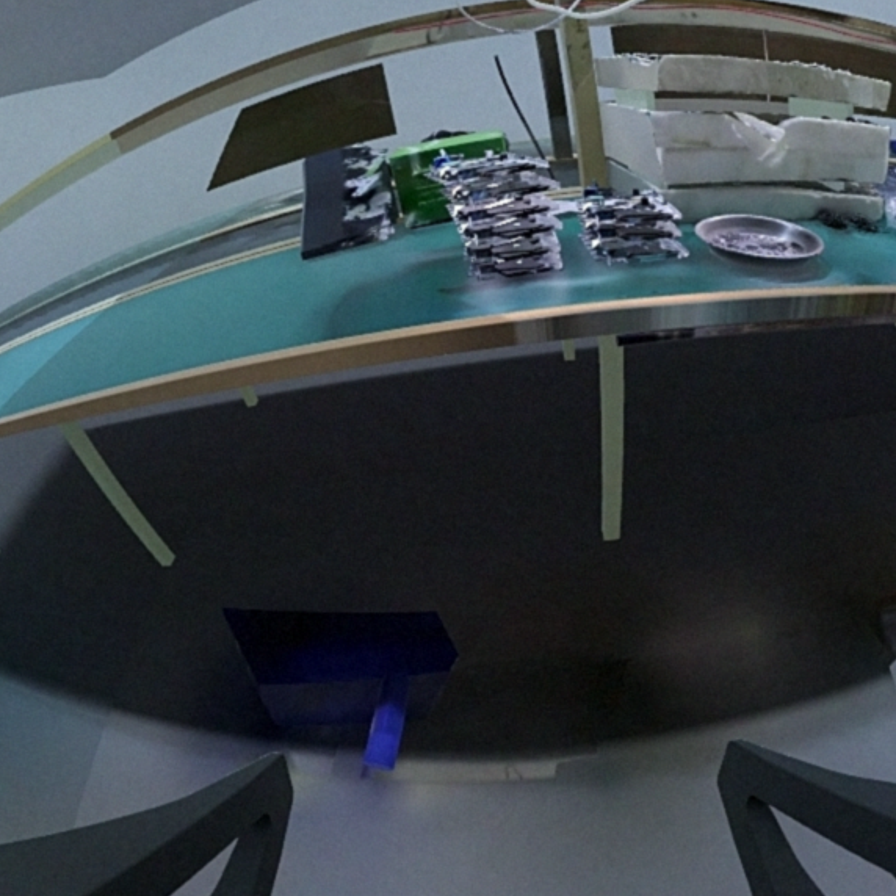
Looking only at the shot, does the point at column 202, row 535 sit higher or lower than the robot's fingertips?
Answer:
Higher.
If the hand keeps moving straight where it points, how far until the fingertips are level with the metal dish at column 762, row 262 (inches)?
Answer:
12.5 inches.
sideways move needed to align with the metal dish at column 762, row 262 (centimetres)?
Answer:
25.0 centimetres right.
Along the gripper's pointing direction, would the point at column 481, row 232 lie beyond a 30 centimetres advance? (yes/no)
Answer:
Yes.
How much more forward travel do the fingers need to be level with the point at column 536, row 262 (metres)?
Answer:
0.386 metres.
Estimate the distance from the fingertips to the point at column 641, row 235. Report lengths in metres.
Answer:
0.449 metres.
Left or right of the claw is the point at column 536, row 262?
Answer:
Right.
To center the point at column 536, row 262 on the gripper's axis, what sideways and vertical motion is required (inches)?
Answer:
2.0 inches right; 7.7 inches up.
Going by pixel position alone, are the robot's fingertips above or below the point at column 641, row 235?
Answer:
Below.
